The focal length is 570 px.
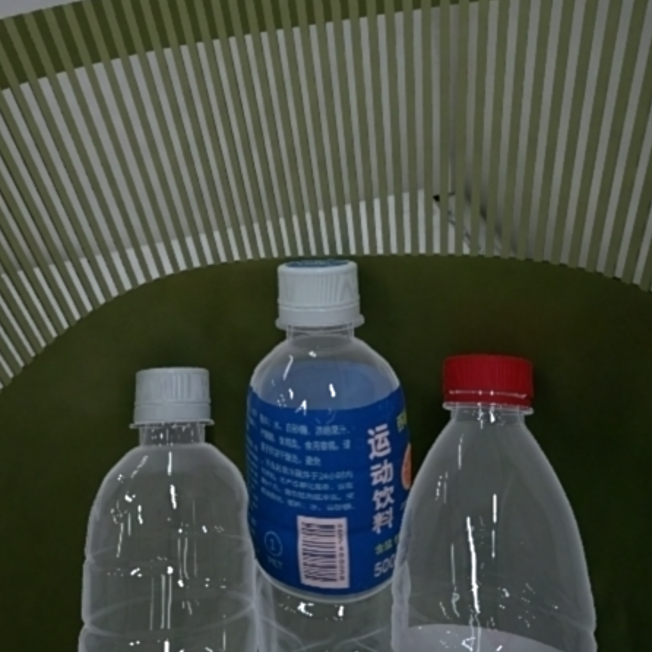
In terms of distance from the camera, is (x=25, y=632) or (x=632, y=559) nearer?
(x=25, y=632)

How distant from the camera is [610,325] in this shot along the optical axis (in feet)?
0.642

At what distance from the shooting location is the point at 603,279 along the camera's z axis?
190 mm

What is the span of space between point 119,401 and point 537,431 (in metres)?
0.174

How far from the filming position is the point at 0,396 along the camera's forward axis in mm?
184

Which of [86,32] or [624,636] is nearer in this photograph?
[86,32]

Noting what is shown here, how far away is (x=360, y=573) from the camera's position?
0.204m

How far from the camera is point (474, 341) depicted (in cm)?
22.9

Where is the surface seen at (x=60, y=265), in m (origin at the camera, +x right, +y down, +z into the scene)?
(-0.097, -0.022, 0.200)

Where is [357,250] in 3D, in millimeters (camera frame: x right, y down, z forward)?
(12, -29, 219)

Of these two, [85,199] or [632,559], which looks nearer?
[85,199]

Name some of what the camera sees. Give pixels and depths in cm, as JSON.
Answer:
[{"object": "olive green bin", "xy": [641, 417], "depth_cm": 20.0}, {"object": "clear plastic bottle", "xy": [149, 610], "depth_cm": 19.1}]

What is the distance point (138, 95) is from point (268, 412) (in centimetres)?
12.1

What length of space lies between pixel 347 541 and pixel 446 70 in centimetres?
16.0

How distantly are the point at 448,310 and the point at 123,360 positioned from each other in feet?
0.438

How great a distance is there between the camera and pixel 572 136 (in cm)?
17.3

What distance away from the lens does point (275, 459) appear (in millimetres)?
201

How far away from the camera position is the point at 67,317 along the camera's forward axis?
0.678ft
